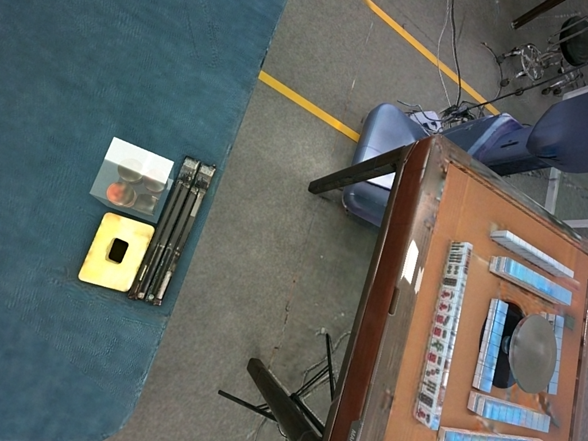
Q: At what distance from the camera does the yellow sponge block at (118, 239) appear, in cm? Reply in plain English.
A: Maybe 46.8 centimetres.
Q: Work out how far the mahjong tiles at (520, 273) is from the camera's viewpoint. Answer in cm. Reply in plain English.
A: The camera is 83.8 centimetres from the mahjong tiles at (520, 273).
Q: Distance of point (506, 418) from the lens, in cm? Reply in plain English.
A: Roughly 77.8 centimetres from the viewpoint.
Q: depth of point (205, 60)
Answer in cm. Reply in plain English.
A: 54.9 centimetres.
